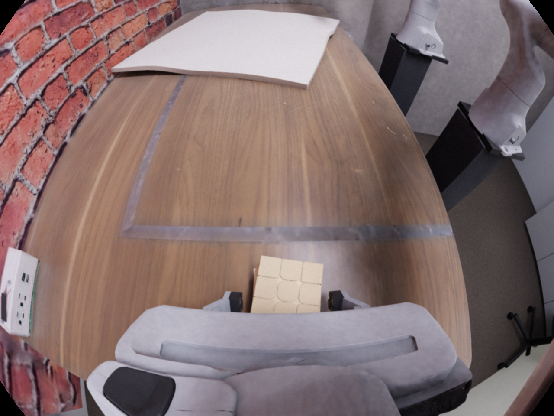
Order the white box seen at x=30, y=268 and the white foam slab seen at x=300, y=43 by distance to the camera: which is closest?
white box
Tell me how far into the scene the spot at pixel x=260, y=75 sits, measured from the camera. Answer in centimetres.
39.7
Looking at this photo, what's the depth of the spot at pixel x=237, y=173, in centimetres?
29.8
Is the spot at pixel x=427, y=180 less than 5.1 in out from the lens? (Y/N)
N
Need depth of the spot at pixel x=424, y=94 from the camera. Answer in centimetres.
127.3
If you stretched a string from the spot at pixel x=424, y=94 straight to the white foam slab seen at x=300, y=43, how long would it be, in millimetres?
1364
